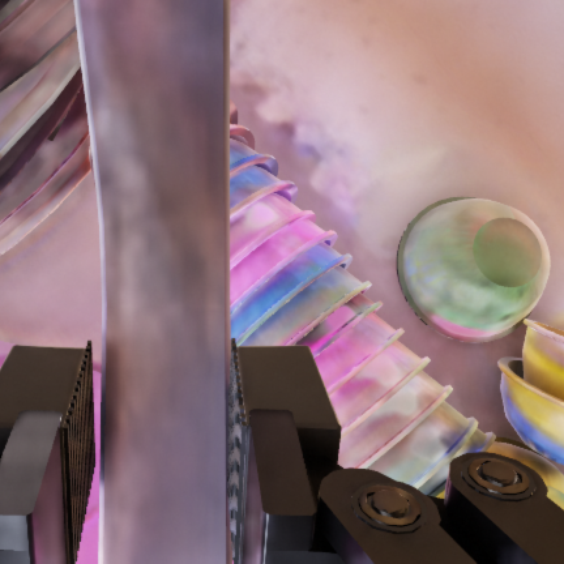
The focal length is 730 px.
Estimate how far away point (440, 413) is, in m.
0.233
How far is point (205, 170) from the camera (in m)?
0.084
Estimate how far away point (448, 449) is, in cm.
22.2
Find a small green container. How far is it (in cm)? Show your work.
Location: (448, 259)
Edges: (398, 245), (542, 293)
Size in pixels = sqrt((542 - 398)^2 + (293 - 245)^2) = 152 px
True size ≈ 5.6 cm
Distance = focal length * true size / size in pixels = 730 * 5.6 / 152 = 26.9 cm
